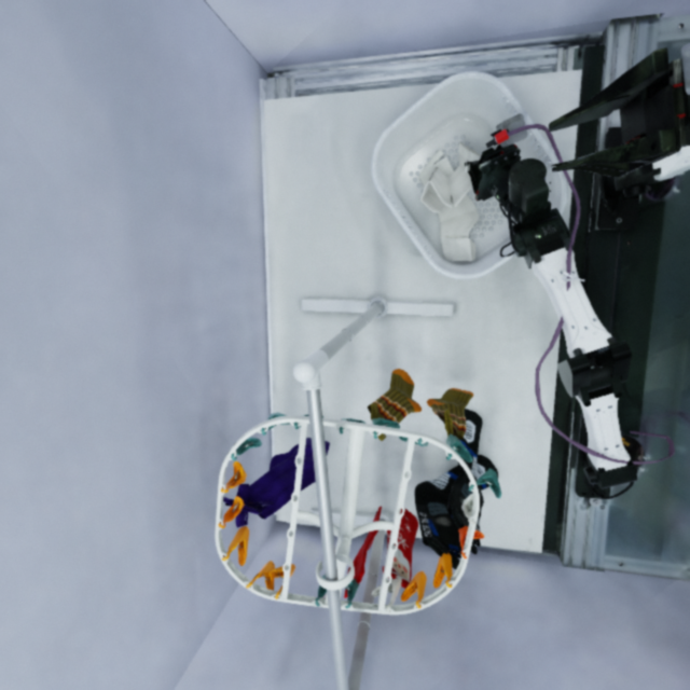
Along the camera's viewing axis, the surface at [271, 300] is 110 cm out.
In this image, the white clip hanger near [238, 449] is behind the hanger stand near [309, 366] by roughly 18 cm.
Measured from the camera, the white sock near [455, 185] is 92 cm away.
